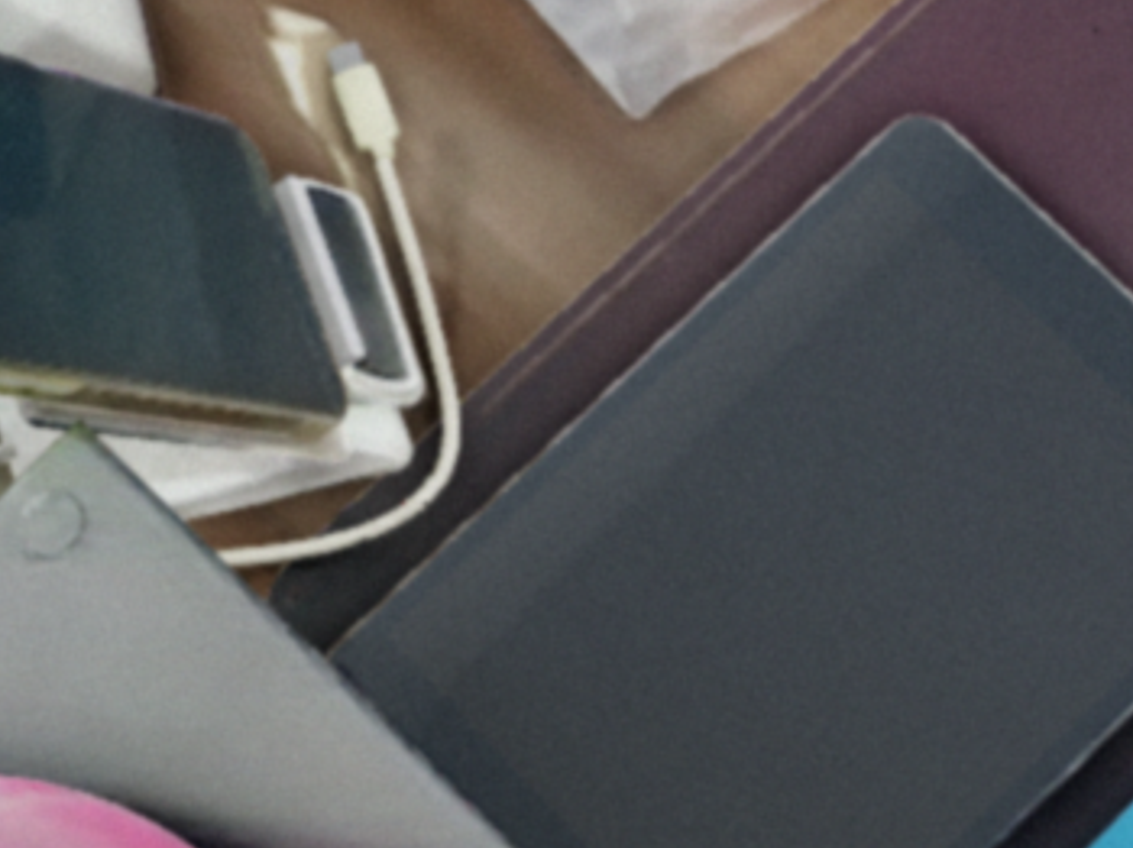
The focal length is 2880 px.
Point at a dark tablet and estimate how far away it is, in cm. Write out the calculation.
Location: (804, 535)
Edge pixels: (631, 368), (1050, 795)
Apparent span = √((1050 − 631)² + (795 − 368)²) = 598 px
Actual span ≈ 13.9 cm
Distance = focal length × actual span ÷ apparent span = 2880 × 13.9 ÷ 598 = 66.9 cm
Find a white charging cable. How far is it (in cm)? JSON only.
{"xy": [377, 127], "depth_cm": 70.7}
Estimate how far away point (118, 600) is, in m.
0.514
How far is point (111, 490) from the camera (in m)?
0.520
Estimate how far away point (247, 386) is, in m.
0.638
